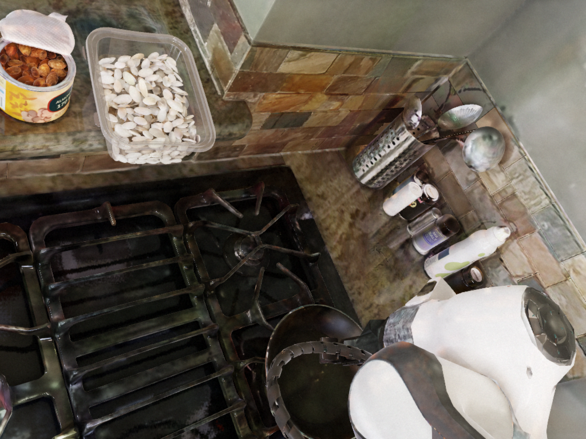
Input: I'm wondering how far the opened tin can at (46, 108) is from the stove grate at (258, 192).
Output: 38.3 centimetres
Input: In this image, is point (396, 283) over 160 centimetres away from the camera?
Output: No
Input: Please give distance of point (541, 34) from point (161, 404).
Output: 88.4 centimetres
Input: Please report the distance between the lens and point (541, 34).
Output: 85.7 centimetres
